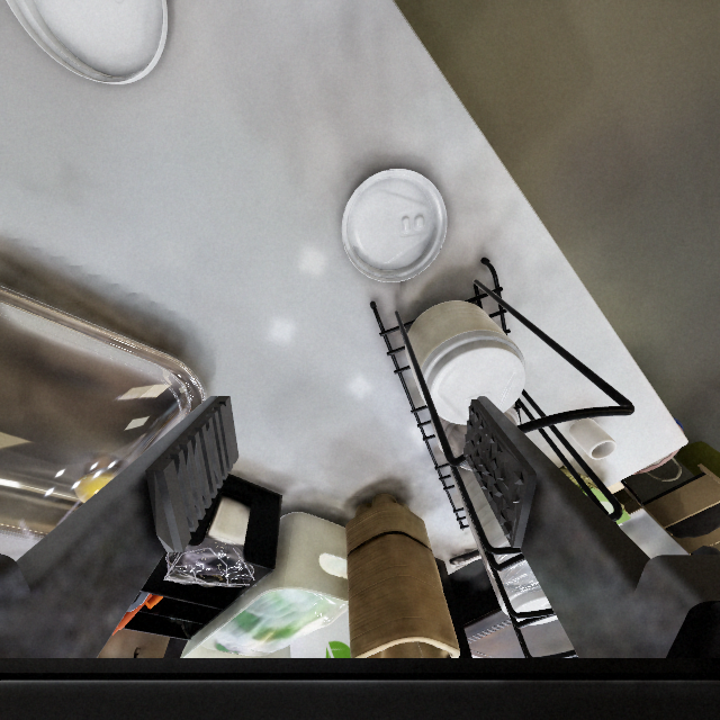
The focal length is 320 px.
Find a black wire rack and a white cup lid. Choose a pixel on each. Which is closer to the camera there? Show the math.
Black wire rack: at (618, 396), depth ≈ 14.6 cm
White cup lid: at (399, 237), depth ≈ 29.8 cm
Compare the depths: 14.6 < 29.8
Answer: black wire rack
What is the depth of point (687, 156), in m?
1.230
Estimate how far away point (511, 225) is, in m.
0.302
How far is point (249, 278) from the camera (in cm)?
30.8
